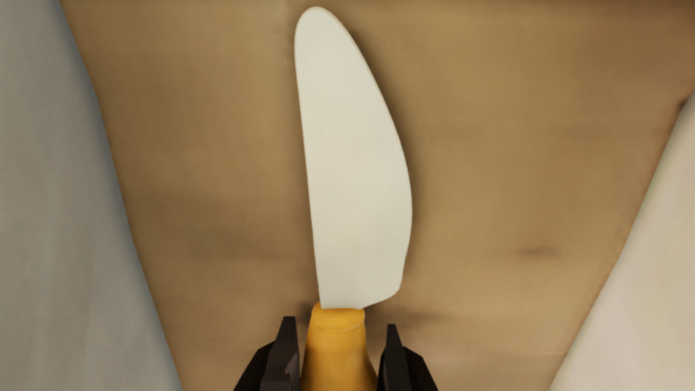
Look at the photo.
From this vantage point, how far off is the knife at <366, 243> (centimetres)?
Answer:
about 9.8 centimetres
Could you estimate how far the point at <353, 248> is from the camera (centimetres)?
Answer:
about 9.9 centimetres
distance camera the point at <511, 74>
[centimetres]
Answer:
about 9.5 centimetres
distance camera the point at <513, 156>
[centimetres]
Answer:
about 10.6 centimetres
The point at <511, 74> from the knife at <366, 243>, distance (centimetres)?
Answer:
about 5.3 centimetres
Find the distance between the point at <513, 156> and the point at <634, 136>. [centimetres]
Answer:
about 3.1 centimetres
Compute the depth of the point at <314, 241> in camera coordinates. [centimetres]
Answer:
about 9.8 centimetres
